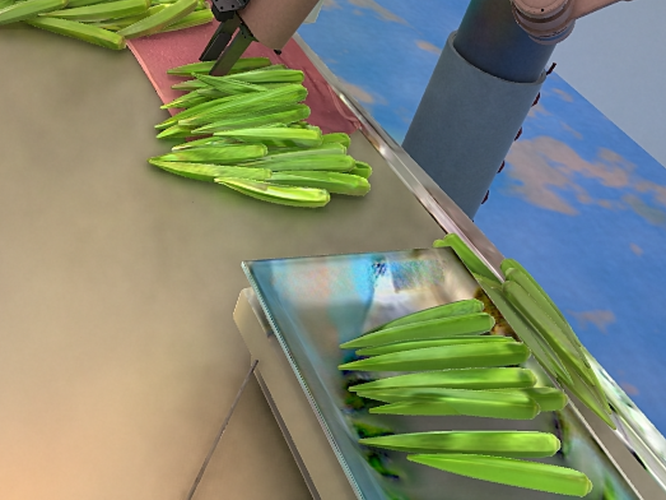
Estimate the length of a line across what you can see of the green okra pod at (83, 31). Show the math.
True size ≈ 13.0 cm
Opposite edges: (33, 17), (127, 44)
Apparent size = √((127 − 33)² + (44 − 17)²) = 98 px
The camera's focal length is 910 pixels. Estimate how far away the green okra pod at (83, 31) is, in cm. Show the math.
Distance = focal length × true size / apparent size = 910 × 13.0 / 98 = 120.7 cm
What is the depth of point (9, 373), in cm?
78.3
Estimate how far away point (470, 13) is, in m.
1.466
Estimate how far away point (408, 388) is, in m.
0.734
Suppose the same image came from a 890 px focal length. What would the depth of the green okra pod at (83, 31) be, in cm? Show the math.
Distance = focal length × true size / apparent size = 890 × 13.0 / 98 = 118.1 cm
